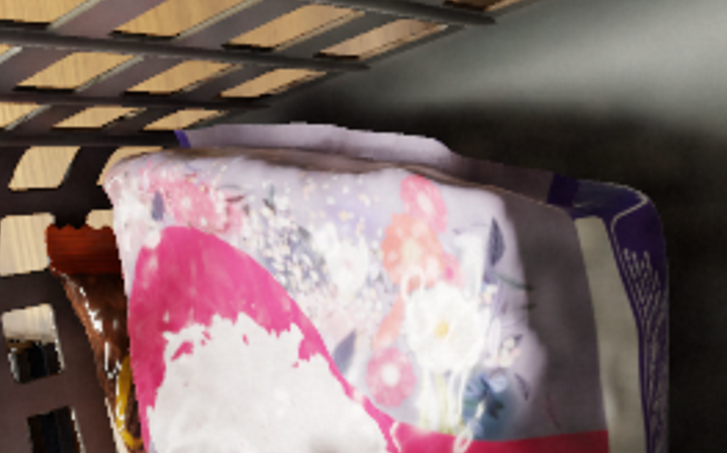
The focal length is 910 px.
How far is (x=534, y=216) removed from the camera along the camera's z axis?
0.14 meters

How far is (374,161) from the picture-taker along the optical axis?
17.5 centimetres

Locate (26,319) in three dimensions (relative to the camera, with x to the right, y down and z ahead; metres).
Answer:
(-0.152, 0.043, 0.434)

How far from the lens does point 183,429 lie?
0.20m

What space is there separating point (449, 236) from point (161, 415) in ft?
0.32

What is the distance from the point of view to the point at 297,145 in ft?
0.64

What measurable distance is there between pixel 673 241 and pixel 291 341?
7.8 centimetres

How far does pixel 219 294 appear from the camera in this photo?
0.20 metres

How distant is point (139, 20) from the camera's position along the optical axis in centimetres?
33.6

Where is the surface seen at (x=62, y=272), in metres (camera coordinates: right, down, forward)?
(-0.079, 0.013, 0.253)

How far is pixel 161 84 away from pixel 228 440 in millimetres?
172

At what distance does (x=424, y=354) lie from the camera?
0.15 m

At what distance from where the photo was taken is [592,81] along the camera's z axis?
18.3 cm

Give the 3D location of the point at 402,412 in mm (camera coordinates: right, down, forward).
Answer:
(7, 31, 149)

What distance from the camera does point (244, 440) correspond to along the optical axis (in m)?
0.19
